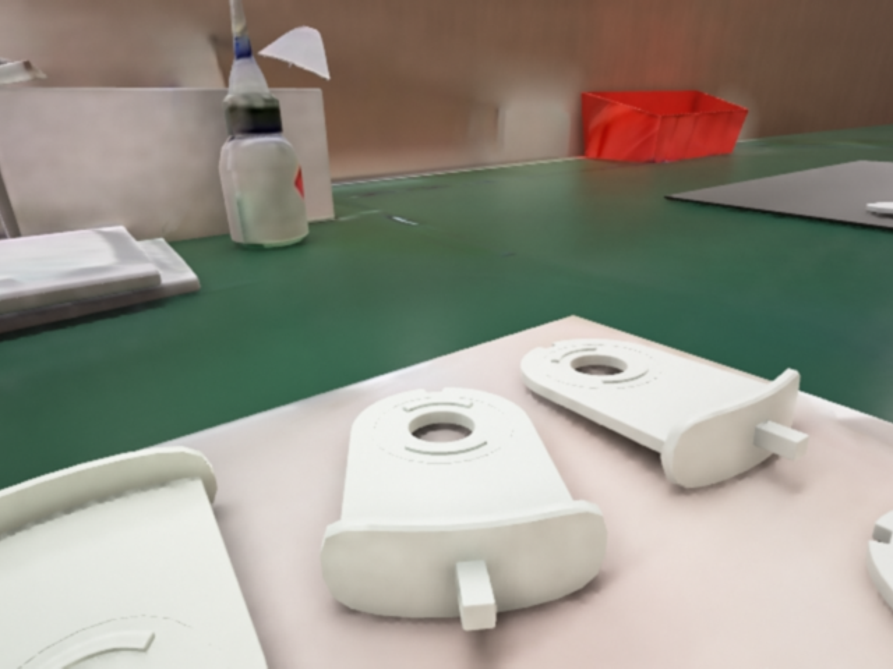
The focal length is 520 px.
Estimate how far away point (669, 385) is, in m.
0.170
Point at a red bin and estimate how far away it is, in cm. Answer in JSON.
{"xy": [639, 137], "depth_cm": 85.4}
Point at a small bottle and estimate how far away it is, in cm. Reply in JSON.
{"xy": [263, 200], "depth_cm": 38.3}
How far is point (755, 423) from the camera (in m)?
0.141
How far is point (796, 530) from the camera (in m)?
0.126
